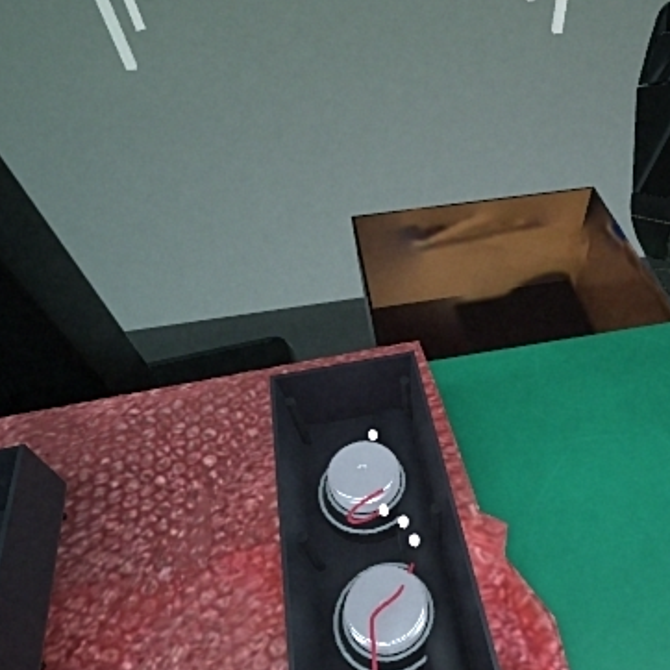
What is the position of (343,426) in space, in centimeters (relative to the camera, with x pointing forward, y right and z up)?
(37.6, 1.4, -7.3)

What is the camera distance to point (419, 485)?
0.311 meters

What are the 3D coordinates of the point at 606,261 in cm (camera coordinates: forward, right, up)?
(85.0, 47.9, 11.4)

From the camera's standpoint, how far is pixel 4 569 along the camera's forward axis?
0.942 ft

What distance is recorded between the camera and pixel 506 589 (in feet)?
0.899

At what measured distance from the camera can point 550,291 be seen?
100.6cm

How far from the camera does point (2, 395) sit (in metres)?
0.720

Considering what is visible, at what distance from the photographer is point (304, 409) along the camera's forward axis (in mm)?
367

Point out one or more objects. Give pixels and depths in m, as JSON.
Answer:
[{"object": "open black box", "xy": [372, 580], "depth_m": 0.256}]

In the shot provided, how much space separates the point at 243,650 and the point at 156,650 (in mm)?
49

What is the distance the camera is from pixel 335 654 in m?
0.266

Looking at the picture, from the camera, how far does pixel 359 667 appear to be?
0.248 meters
